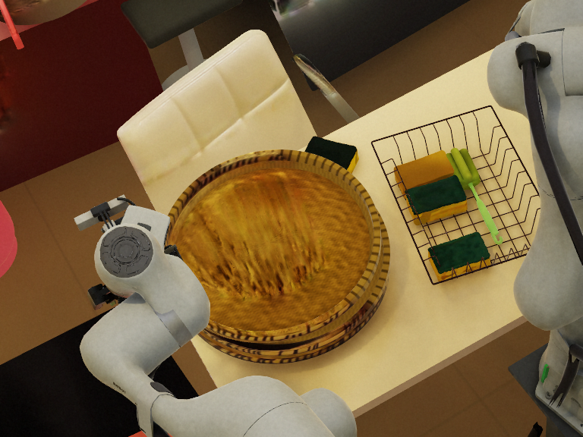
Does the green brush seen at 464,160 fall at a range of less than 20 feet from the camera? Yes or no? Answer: yes
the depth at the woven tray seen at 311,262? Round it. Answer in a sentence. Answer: The distance between the lens and the woven tray seen at 311,262 is 7 feet.
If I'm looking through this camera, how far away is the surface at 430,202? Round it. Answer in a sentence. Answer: Looking through the camera, the surface at 430,202 is about 7 feet away.
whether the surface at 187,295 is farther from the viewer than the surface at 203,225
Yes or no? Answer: no
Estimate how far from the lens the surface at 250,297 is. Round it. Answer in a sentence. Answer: The estimated depth of the surface at 250,297 from the camera is 7 feet.
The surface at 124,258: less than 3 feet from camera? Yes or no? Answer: no
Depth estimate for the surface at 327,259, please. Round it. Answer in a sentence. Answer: The surface at 327,259 is at a depth of 7 feet.
